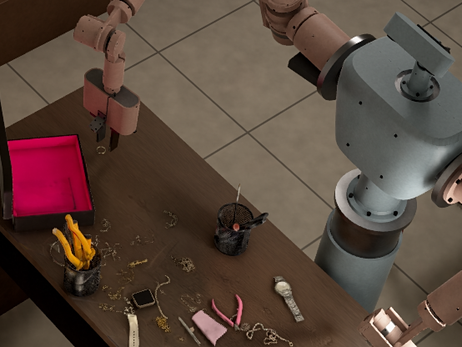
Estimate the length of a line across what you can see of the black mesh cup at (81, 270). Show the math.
Real size ≈ 7.8 cm
Opposite edges: (64, 270), (99, 270)
Size in the image = 99 - 64 = 35 px
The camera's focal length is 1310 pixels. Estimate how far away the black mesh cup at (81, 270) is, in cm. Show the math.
Depth = focal length × real size / size in the image = 1310 × 7.8 / 35 = 291.9 cm
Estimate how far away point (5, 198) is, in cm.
290.5
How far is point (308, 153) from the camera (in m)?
4.24
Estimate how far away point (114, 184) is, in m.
3.12
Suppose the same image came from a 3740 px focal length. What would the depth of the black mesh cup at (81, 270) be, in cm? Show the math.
Depth = focal length × real size / size in the image = 3740 × 7.8 / 35 = 833.5 cm
